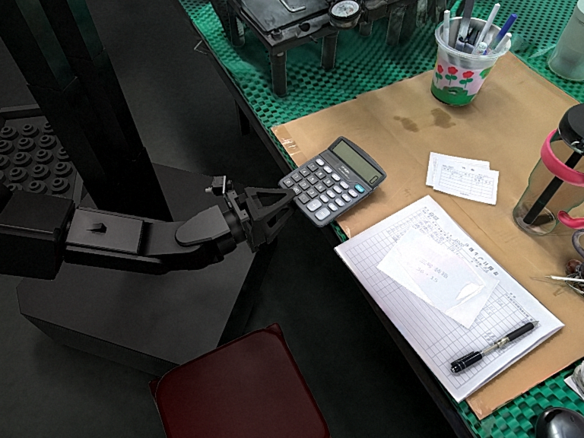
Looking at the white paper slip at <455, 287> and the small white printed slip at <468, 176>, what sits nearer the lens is the white paper slip.
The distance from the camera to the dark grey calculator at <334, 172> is 74.1 cm.
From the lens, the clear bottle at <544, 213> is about 64.6 cm away.
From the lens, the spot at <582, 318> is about 60.8 cm away.
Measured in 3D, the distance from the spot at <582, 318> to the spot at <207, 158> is 151.0 cm.
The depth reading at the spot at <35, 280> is 123.1 cm.
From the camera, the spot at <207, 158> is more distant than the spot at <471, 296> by 122.8 cm.
